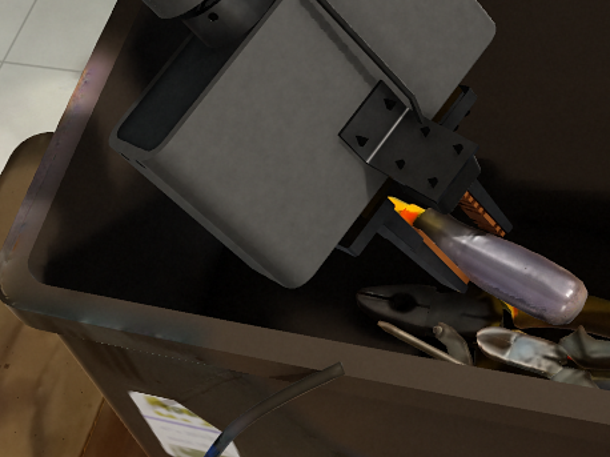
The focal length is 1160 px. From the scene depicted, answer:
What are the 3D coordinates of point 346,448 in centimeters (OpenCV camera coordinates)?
(1.9, 9.8, 52.0)

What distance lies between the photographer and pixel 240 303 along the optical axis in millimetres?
673

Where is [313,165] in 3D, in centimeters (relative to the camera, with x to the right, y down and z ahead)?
(0.3, -2.3, 43.4)

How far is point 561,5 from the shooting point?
0.534m

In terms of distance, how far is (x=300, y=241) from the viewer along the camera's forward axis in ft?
1.441

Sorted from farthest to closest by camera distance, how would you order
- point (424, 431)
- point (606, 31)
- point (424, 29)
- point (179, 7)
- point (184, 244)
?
point (184, 244) → point (606, 31) → point (424, 431) → point (424, 29) → point (179, 7)

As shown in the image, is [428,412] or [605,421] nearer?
[605,421]

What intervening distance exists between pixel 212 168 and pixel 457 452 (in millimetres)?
168

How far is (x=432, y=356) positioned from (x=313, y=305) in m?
0.076

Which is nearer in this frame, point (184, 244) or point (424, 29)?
point (424, 29)

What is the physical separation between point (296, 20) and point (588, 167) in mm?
261

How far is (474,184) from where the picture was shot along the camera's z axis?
1.629ft

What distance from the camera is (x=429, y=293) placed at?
2.082ft

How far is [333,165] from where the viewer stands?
1.440ft

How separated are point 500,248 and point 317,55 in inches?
5.25

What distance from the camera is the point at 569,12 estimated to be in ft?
1.759

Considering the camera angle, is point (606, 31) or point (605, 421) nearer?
point (605, 421)

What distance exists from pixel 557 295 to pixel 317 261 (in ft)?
0.351

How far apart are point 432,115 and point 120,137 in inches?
4.79

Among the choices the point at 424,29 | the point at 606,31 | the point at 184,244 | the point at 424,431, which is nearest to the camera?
the point at 424,29

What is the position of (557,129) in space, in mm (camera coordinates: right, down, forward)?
(132, -52, 604)

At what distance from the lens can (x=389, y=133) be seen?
0.445 metres

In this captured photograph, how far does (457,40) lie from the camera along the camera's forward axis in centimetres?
45.4
